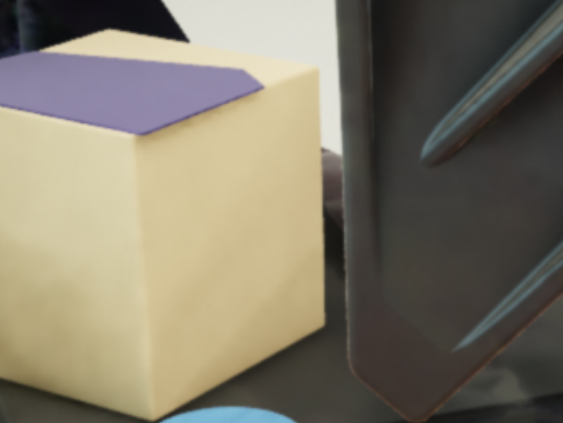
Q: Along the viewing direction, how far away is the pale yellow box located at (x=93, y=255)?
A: 1.3 m
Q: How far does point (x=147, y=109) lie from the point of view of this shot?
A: 1.3 m
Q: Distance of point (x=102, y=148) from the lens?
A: 1.3 m
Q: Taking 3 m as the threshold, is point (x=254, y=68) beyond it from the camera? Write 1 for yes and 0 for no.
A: 0
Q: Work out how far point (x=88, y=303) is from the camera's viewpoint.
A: 1.3 m
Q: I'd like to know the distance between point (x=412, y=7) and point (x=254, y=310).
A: 1.2 m
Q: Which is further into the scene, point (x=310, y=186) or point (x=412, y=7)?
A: Point (x=310, y=186)
